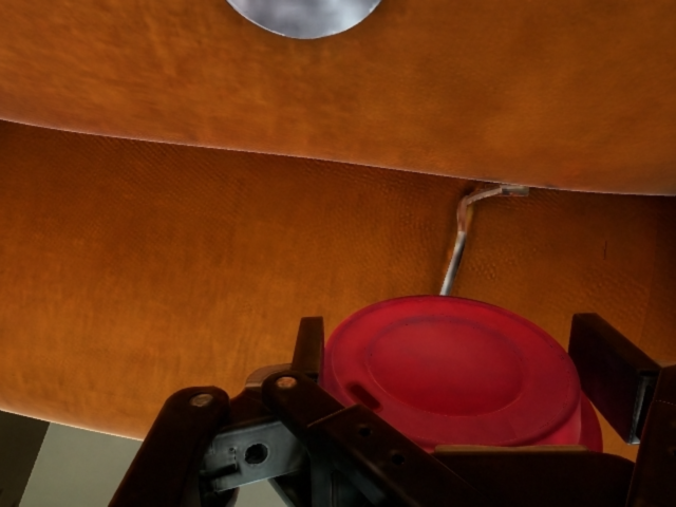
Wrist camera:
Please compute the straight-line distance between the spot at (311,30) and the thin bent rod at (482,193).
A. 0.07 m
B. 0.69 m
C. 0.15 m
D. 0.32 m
C.
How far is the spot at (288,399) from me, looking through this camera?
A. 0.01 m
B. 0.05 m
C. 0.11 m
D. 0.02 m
C.
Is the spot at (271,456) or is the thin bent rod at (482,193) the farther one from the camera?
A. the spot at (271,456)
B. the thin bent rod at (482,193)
B.
